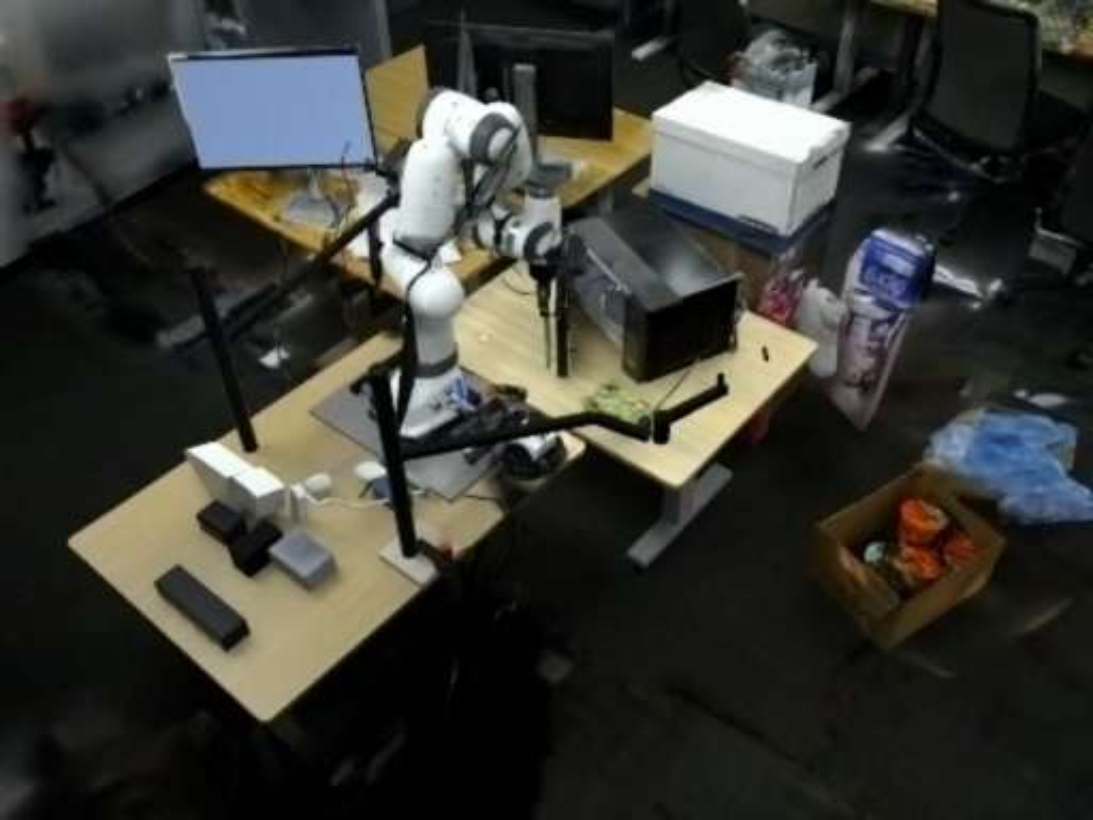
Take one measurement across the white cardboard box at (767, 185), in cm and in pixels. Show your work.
Actual size ≈ 56.8 cm
Edge pixels: (649, 178), (834, 189)
Size in pixels = √((834 − 649)² + (189 − 178)²) = 185 px
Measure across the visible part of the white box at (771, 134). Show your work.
Actual size ≈ 51.7 cm
Edge pixels: (668, 103), (830, 152)
Size in pixels = √((830 − 668)² + (152 − 103)²) = 169 px
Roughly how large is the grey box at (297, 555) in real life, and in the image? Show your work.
Actual size ≈ 13.0 cm
Edge pixels: (277, 540), (328, 578)
Size in pixels = √((328 − 277)² + (578 − 540)²) = 64 px
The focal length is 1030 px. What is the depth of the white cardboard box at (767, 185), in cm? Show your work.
Depth = focal length × actual size ÷ size in pixels = 1030 × 56.8 ÷ 185 = 316.2 cm
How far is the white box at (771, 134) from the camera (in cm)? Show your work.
Depth = focal length × actual size ÷ size in pixels = 1030 × 51.7 ÷ 169 = 315.1 cm
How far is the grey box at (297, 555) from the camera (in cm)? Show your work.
Depth = focal length × actual size ÷ size in pixels = 1030 × 13.0 ÷ 64 = 209.2 cm
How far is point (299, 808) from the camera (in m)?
2.503
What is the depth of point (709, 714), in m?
2.783
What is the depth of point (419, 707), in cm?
260.3
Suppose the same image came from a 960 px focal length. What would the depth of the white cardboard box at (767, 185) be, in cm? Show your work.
Depth = focal length × actual size ÷ size in pixels = 960 × 56.8 ÷ 185 = 294.7 cm
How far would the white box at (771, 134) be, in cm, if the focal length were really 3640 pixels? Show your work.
Depth = focal length × actual size ÷ size in pixels = 3640 × 51.7 ÷ 169 = 1113.5 cm
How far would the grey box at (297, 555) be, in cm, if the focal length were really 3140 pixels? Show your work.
Depth = focal length × actual size ÷ size in pixels = 3140 × 13.0 ÷ 64 = 637.8 cm
